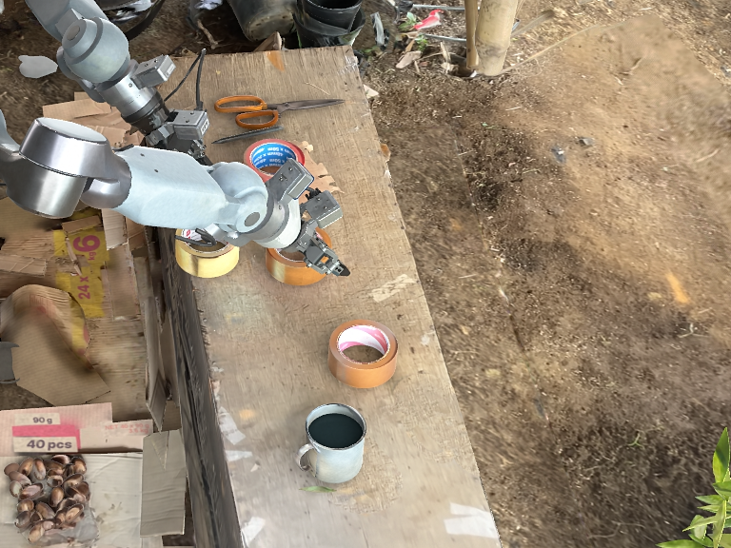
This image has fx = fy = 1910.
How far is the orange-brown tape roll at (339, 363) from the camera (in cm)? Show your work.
Physical size ≈ 10.3 cm
Edge pixels: (328, 353), (396, 353)
Size in the image = 396 - 328 = 68 px
Depth = focal length * physical size / size in the image = 1910 * 10.3 / 68 = 289.3 cm
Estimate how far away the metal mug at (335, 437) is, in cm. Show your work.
Physical size ≈ 11.5 cm
Edge pixels: (322, 481), (345, 404)
Size in the image = sqrt((345 - 322)^2 + (481 - 404)^2) = 80 px
Depth = focal length * physical size / size in the image = 1910 * 11.5 / 80 = 274.6 cm
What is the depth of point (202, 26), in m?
3.90
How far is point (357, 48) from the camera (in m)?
3.89
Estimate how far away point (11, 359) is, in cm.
323.6
